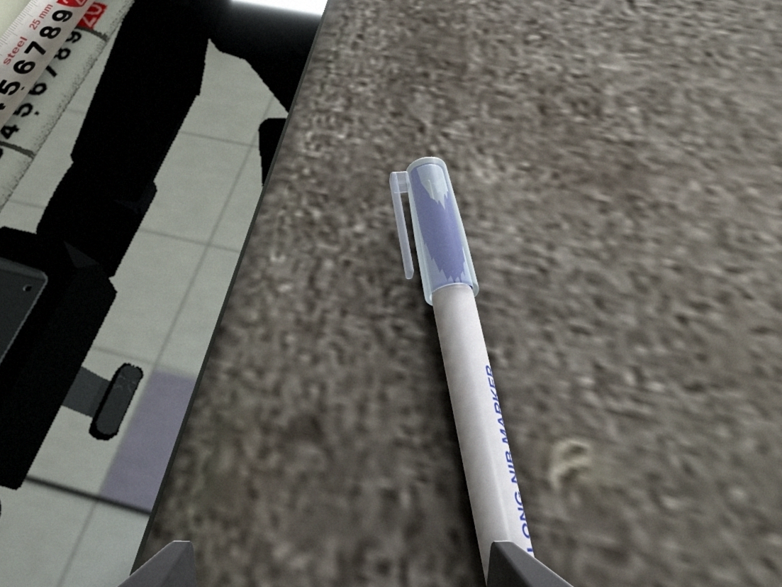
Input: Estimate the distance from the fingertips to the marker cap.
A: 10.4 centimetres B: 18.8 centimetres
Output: A: 10.4 centimetres
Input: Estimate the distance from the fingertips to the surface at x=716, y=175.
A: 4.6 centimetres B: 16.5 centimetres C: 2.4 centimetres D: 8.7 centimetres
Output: B: 16.5 centimetres
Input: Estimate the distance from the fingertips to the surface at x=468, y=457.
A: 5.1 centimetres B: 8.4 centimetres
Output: A: 5.1 centimetres
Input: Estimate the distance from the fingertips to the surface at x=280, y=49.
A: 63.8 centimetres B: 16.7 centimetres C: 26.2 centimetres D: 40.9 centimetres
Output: B: 16.7 centimetres
